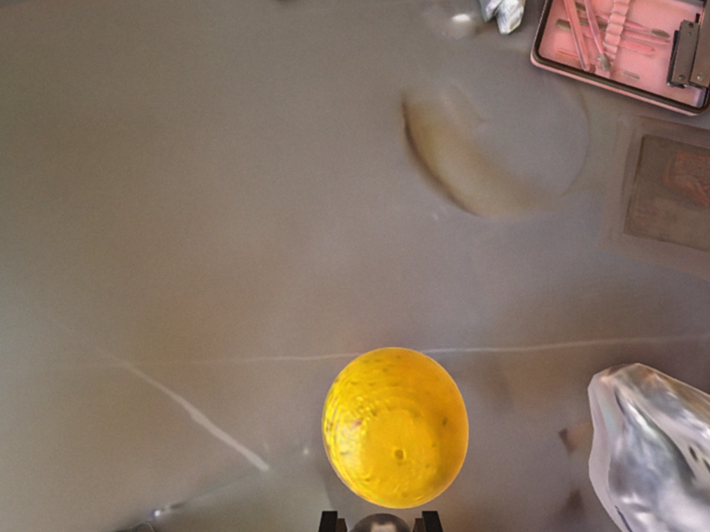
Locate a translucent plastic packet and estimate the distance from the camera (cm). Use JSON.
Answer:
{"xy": [690, 169], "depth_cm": 26.5}

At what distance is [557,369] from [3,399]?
0.41 m

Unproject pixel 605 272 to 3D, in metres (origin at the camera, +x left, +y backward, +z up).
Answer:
(-0.201, -0.266, -0.005)

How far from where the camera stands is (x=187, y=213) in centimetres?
26.9

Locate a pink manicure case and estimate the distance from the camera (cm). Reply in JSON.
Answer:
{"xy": [656, 5], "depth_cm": 28.3}

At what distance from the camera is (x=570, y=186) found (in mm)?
272

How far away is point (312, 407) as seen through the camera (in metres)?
0.26

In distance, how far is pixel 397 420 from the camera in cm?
15.6

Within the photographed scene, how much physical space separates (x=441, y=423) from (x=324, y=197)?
0.599ft

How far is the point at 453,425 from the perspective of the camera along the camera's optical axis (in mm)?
162

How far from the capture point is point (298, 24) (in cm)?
28.3

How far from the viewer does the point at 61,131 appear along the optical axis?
0.27 m

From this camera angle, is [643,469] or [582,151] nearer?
[643,469]

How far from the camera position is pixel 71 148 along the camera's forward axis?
0.896 feet

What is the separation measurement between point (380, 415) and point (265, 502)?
0.16 meters

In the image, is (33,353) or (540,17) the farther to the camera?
(540,17)

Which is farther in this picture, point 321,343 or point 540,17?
point 540,17

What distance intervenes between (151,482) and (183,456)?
0.093 feet

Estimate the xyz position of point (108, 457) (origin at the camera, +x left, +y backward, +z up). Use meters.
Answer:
(0.179, -0.253, -0.140)
